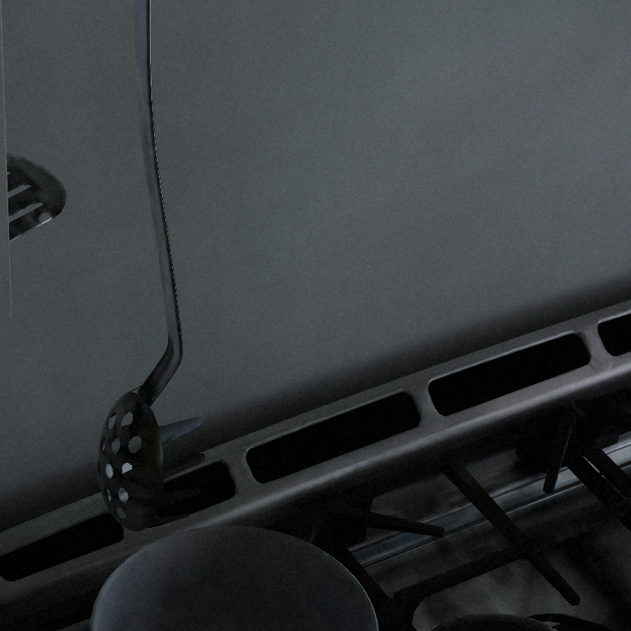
Between the surface at (3, 351) and the slotted spatula at (25, 174), the lens is nearest to the slotted spatula at (25, 174).
The scene depth at the surface at (614, 363) is 1.78 m.
In this image, the depth of the surface at (564, 593) is roughly 1.61 m.
The actual distance between the surface at (123, 400) and the surface at (3, 351) is close to 0.39 m.
The camera's distance to the surface at (111, 47) comes out to 1.45 m.
Out of the surface at (2, 561) and the surface at (123, 400), closest to the camera is the surface at (123, 400).
The distance of the surface at (564, 593) from the slotted spatula at (25, 174) is about 0.50 m.
